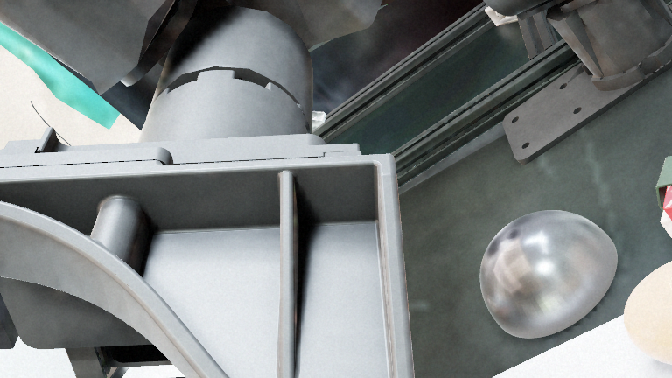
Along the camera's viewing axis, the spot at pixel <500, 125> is 22.4 in out.
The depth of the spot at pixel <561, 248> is 14.8 in.
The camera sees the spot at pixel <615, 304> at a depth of 14.5 in.
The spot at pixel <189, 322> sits 6.2 in from the camera.
